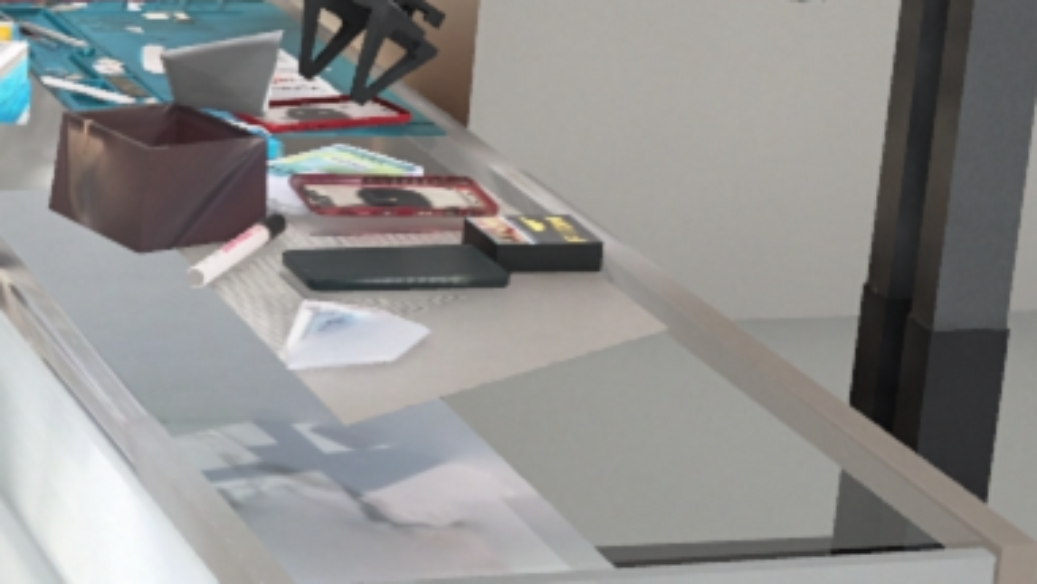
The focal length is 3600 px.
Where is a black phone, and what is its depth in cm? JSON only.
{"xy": [351, 264], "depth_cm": 257.4}
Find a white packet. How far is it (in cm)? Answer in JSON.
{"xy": [375, 335], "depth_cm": 242.5}
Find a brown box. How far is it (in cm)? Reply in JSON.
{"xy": [147, 186], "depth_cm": 258.4}
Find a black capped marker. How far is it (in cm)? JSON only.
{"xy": [215, 262], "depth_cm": 253.8}
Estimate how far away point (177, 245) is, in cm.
260.4
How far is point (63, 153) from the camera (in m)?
2.66
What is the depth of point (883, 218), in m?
3.36
